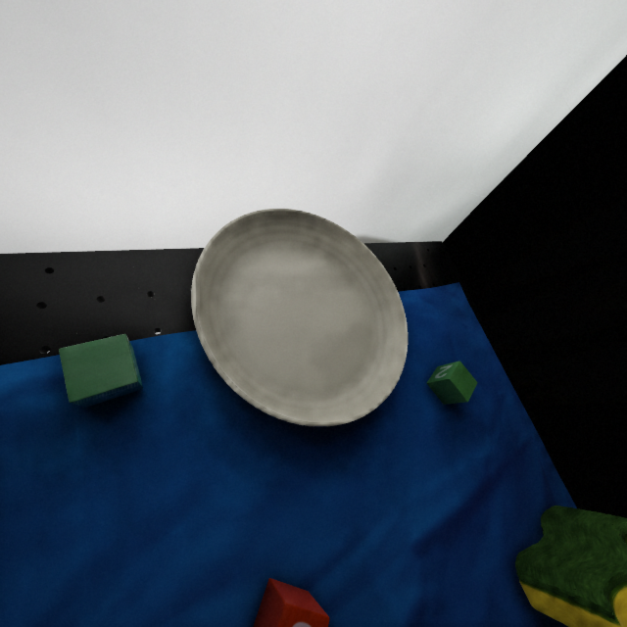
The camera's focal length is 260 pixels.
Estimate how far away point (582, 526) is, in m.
0.25
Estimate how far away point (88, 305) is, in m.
0.18
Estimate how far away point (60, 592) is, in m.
0.13
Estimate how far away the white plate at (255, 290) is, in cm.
21.6
